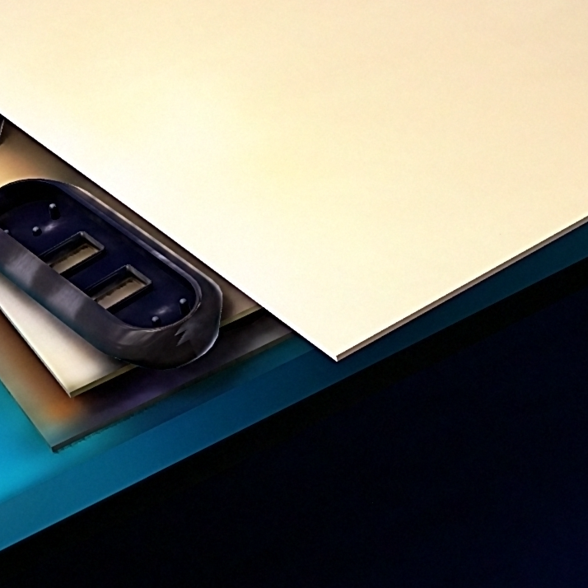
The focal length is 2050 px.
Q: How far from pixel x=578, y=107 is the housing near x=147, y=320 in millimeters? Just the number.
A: 217
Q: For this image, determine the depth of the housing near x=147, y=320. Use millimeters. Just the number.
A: 883
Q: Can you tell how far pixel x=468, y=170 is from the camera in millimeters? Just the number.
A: 901
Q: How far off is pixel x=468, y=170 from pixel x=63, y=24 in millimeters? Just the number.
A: 264
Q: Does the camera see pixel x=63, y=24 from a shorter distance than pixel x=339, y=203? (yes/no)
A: No.
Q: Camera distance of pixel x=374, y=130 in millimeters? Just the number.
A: 937
